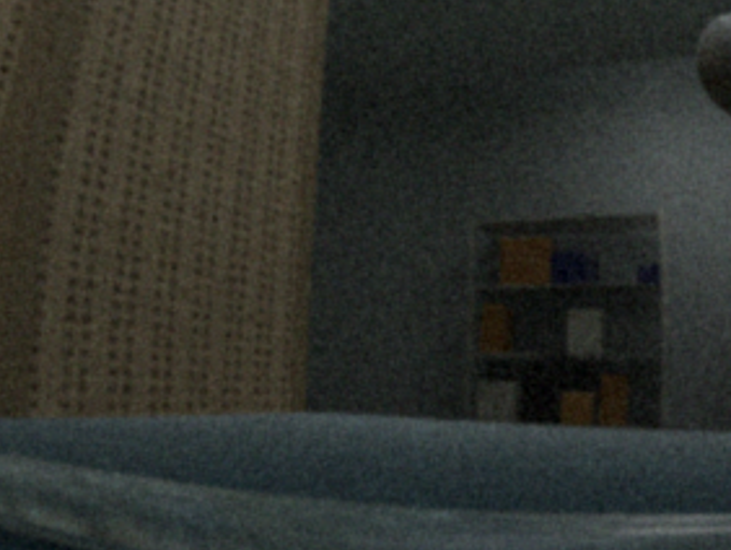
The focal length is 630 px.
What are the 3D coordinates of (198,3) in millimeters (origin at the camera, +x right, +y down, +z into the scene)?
(-232, -384, 809)

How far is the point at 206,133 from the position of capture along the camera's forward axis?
32.11 inches

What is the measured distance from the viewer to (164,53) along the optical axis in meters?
0.756

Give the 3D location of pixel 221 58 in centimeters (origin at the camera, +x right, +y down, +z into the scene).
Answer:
(-20.3, -31.1, 84.6)

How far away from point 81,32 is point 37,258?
272 mm

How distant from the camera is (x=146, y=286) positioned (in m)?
0.718

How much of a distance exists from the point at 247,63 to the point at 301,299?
14.55 inches

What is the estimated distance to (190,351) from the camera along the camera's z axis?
769 mm

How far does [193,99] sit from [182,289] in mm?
254

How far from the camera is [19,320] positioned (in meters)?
0.567

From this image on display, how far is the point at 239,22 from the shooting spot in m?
0.880

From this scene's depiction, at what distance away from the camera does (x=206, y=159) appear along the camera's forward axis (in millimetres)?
814

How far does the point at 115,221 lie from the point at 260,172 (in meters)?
0.273

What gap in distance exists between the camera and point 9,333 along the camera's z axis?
556 mm

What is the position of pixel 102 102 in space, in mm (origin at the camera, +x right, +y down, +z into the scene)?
(-305, -206, 673)

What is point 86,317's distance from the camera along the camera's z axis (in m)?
0.642
